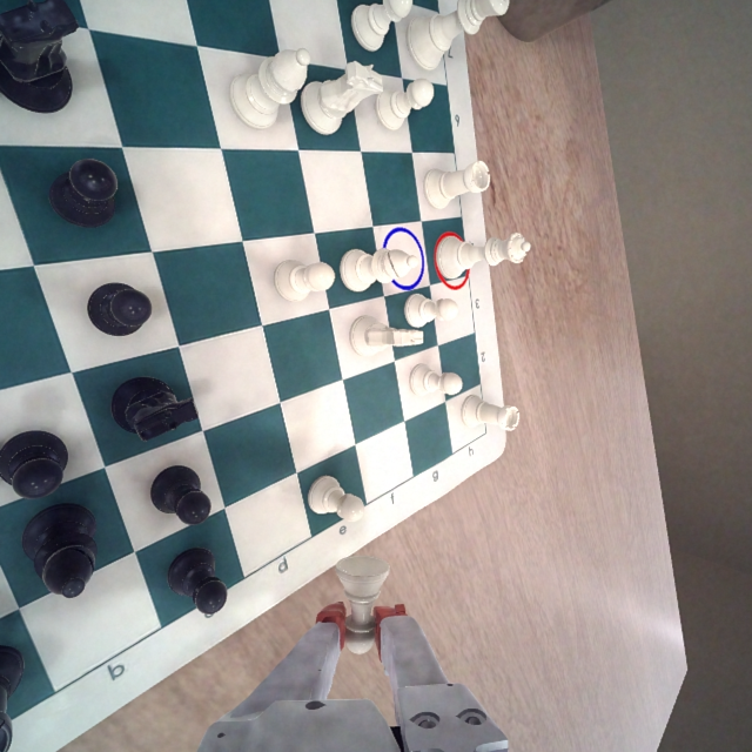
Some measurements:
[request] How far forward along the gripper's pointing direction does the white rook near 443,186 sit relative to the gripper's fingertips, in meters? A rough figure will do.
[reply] about 0.09 m
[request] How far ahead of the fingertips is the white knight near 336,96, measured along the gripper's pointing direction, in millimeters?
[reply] about 33 mm
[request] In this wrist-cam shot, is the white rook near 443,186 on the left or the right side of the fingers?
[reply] right
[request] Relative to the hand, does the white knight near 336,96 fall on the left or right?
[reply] left
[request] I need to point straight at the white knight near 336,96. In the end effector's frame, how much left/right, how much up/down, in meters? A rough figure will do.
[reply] 0.02 m to the left, then 0.22 m up
